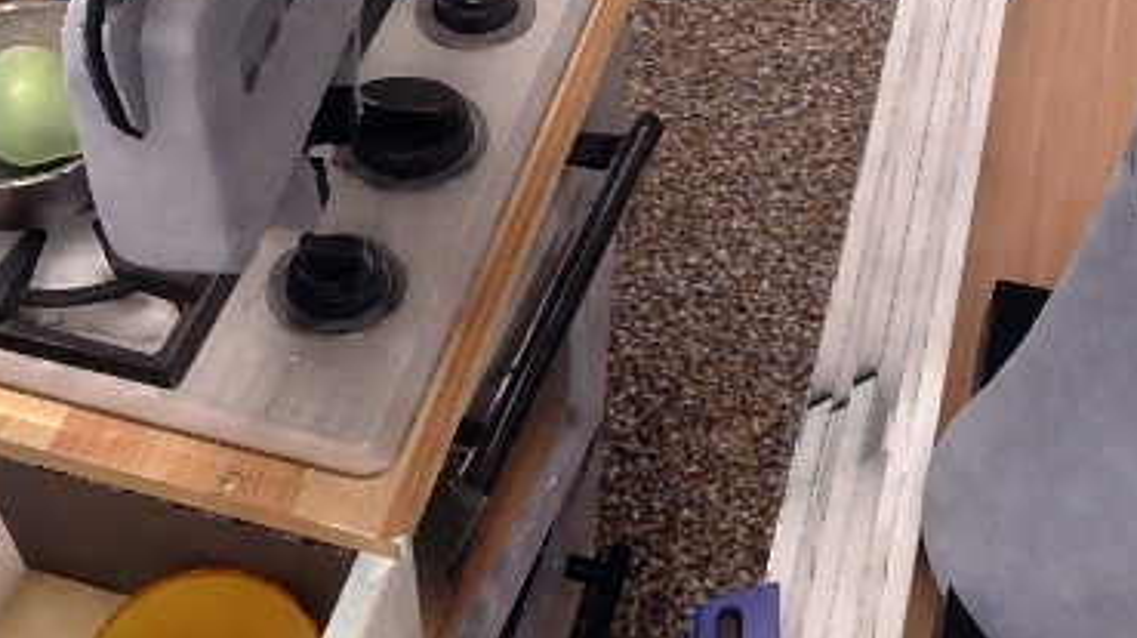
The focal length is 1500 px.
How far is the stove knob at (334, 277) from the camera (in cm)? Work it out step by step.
True span ~ 3.4 cm
Opposite edges: (287, 277), (387, 277)
Apparent span = 387 - 287 = 100 px
Distance from the camera = focal length * true span / apparent span = 1500 * 3.4 / 100 = 51.0 cm
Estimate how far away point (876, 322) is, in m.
0.493
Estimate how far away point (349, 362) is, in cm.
50.5
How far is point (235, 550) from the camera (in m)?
0.514
